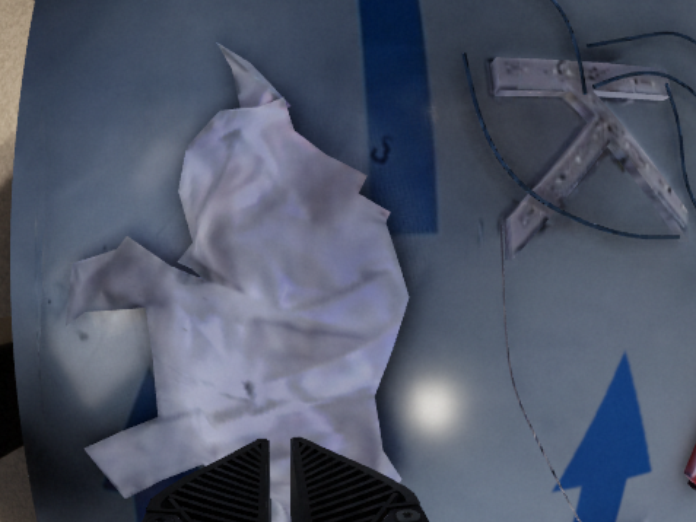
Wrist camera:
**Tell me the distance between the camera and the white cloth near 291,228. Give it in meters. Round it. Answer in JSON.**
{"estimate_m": 0.18}

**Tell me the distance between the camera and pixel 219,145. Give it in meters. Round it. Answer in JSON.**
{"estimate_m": 0.20}

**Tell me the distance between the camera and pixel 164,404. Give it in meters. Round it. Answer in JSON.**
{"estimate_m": 0.21}

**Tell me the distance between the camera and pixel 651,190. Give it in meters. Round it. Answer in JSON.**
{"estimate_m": 0.20}

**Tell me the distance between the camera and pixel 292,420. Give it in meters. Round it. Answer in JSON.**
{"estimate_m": 0.19}

